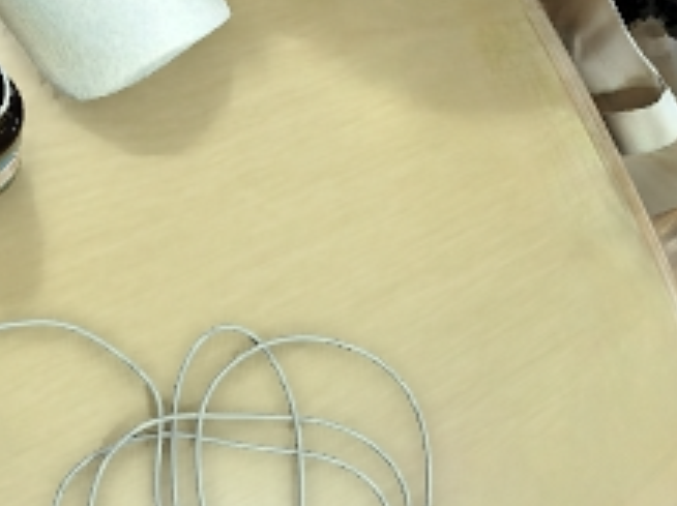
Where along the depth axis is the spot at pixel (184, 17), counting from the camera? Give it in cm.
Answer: The camera is 38.5 cm from the spot at pixel (184, 17).
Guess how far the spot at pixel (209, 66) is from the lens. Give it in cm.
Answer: The depth is 44.0 cm.
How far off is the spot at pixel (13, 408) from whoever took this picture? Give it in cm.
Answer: It's about 36.4 cm away.
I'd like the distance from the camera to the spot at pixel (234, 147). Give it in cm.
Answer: 43.5 cm, roughly.
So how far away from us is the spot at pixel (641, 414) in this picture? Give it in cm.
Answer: 50.4 cm from the camera.
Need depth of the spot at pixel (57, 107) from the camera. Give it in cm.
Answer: I'd say 40.2 cm.
